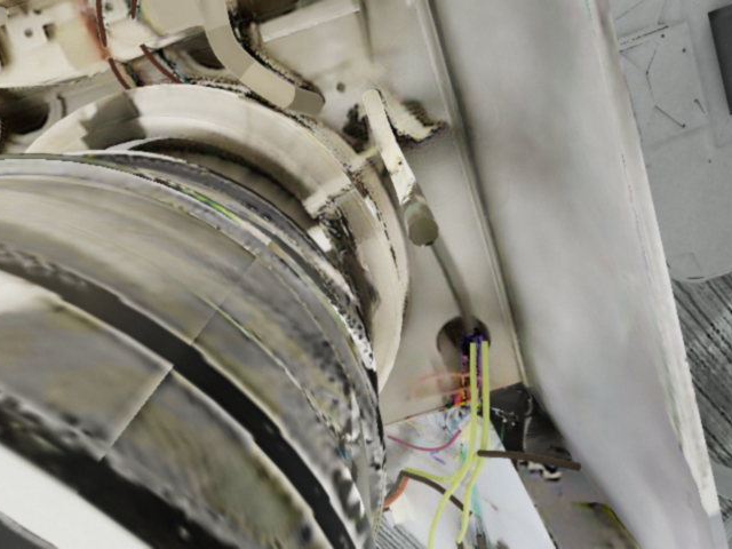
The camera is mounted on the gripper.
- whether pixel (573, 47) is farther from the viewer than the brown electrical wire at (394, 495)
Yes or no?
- No
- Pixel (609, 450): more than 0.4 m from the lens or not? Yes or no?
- No
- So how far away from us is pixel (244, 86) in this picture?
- 0.318 m
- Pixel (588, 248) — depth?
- 0.179 m
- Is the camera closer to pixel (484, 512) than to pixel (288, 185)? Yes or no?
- No
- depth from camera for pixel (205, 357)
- 0.081 m
